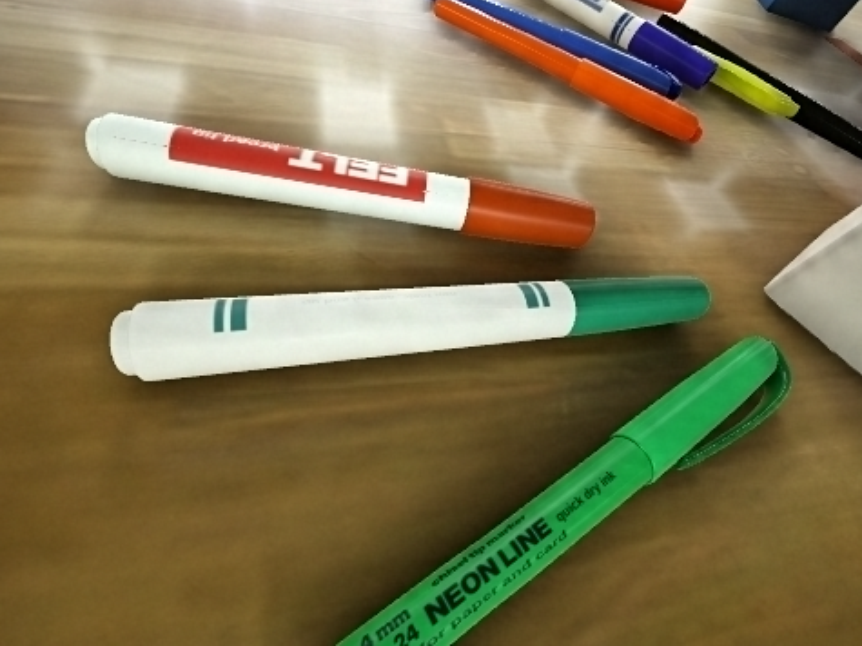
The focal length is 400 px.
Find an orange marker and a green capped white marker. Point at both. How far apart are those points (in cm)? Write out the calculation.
Orange marker: at (565, 66), depth: about 17.6 cm
Green capped white marker: at (224, 343), depth: about 7.1 cm
Gap in the image plane: about 15.2 cm
Depth gap = 17.6 - 7.1 = 10.5 cm
Total distance = sqrt(gap in the image plane^2 + depth gap^2) = sqrt(15.2^2 + 10.5^2) = 18.5 cm
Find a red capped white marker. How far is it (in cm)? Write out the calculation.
Position in the image: (412, 191)
Edges: (85, 140), (468, 203)
Apparent size = sqrt((468 - 85)^2 + (203 - 140)^2) = 388 px
Real size: about 9.2 cm
Distance from the camera = focal length * real size / apparent size = 400 * 9.2 / 388 = 9.5 cm
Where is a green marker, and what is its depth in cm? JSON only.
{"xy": [411, 617], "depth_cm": 5.8}
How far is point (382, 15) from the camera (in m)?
0.185
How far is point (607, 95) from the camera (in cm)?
17.4
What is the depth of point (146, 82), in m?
0.126
